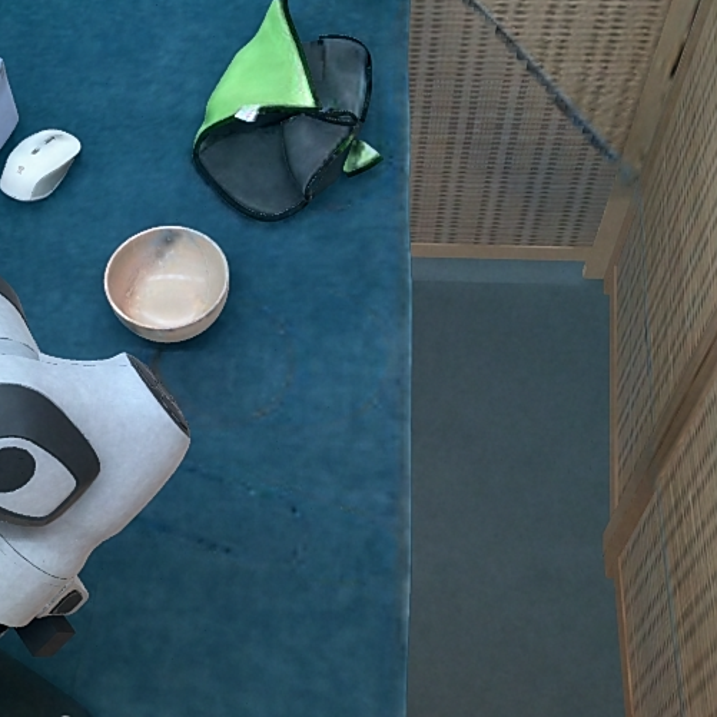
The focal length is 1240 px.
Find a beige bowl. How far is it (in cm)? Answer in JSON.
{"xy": [169, 268], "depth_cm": 123.0}
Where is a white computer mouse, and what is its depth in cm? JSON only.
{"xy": [39, 155], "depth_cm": 130.1}
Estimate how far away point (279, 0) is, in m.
1.37
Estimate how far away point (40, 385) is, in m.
0.73
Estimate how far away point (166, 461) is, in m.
0.78
